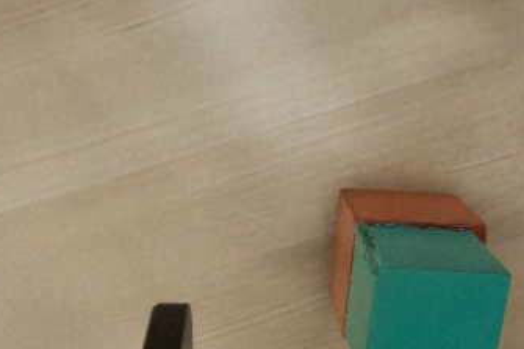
(1) In the tool frame, what's the up-or-down component of the offset to the green block at (423, 337) from the tool axis? Use inches. Use a full sentence.
Solution: On the wrist cam picture, the green block at (423, 337) is away from where the fingers aim, vertically, by 2.1 in down.
(2) If I want the jaws centered on point (277, 74) vertically in the wrist view, how far up or down do I go? Use inches. Use a full sentence.
Solution: In the eye-in-hand camera, the up/down gap between the gripper's aim and point (277, 74) is 0.7 in up.
(3) what's the side-to-side gap from the fingers to the green block at (423, 337)
Use inches. Use a full sentence.
Solution: Measured sideways from the fingers, the position of the green block at (423, 337) is 1.1 in to the right.
(4) how far the red-orange block at (377, 202) from gripper fingers
Use inches. Use a full sentence.
Solution: The distance from the fingertips to the red-orange block at (377, 202) is 6.6 in.
(5) left/right distance from the fingertips to point (498, 191)
Use inches. Use a full sentence.
Solution: To be in line with point (498, 191), the fingertips should slide 3.1 in to the right.
(6) Say whether point (277, 74) is left of the gripper.
Solution: Yes.
